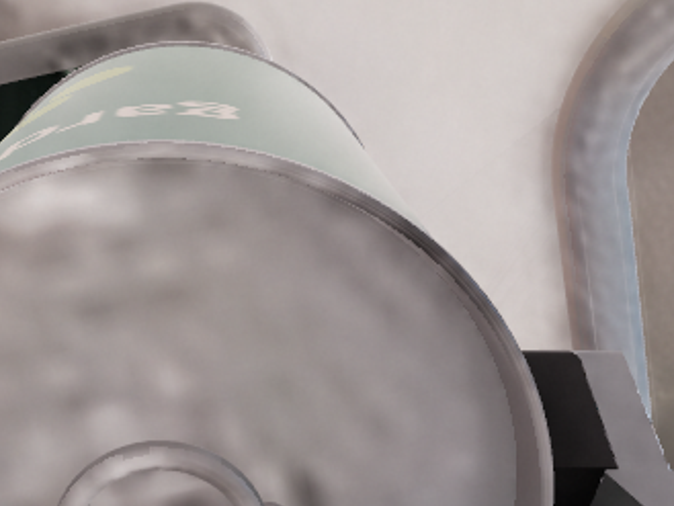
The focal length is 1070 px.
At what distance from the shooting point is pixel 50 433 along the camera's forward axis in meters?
0.09

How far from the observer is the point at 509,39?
8.11 inches

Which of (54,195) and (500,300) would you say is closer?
(54,195)

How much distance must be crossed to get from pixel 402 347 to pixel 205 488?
0.072ft

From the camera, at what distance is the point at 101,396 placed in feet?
0.30

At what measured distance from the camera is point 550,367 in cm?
11.5

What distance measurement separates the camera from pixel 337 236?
9.0cm

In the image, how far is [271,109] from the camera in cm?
11.2

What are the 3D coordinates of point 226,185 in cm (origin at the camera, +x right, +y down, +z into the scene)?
(-0.9, -0.6, 8.7)

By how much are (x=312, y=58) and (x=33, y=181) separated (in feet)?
0.40

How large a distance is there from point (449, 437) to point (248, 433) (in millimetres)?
18

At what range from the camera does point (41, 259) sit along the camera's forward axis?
0.287 feet

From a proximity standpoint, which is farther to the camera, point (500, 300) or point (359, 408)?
point (500, 300)

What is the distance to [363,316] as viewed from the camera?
92 mm

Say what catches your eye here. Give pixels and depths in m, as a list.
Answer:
- tin can (119, 486): 0.095 m

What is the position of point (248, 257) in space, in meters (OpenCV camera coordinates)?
(-0.007, 0.000, 0.089)

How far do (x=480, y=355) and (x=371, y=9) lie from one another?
0.392 feet
